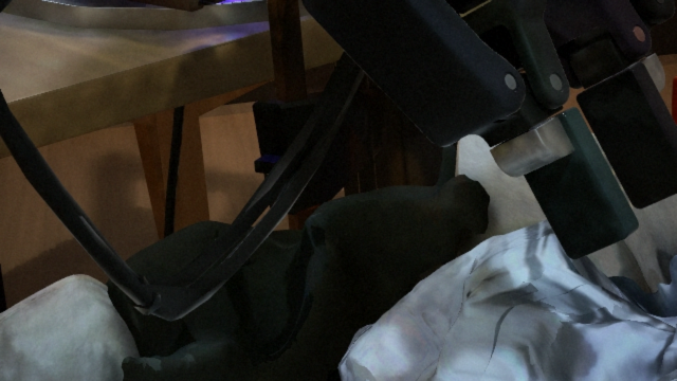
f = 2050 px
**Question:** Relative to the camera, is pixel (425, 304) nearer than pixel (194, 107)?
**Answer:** Yep.

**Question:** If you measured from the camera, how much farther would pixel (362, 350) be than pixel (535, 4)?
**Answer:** 12.5 cm.

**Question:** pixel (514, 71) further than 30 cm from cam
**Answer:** Yep.

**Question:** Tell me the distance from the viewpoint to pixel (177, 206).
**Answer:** 218.3 cm.

